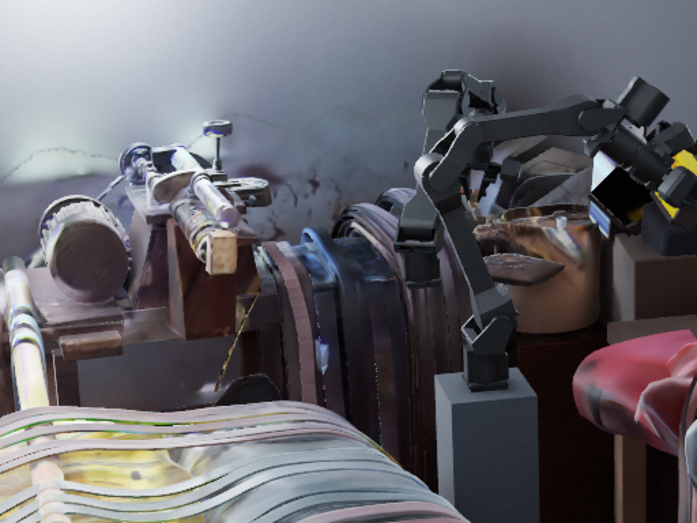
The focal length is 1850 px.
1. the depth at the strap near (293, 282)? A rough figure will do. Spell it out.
Three hundred seventy-five centimetres
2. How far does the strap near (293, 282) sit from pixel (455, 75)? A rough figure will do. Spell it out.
Fifty-three centimetres
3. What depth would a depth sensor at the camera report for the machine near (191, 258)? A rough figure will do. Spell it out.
Three hundred fifty-six centimetres
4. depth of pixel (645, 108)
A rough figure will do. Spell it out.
Two hundred eighty-nine centimetres
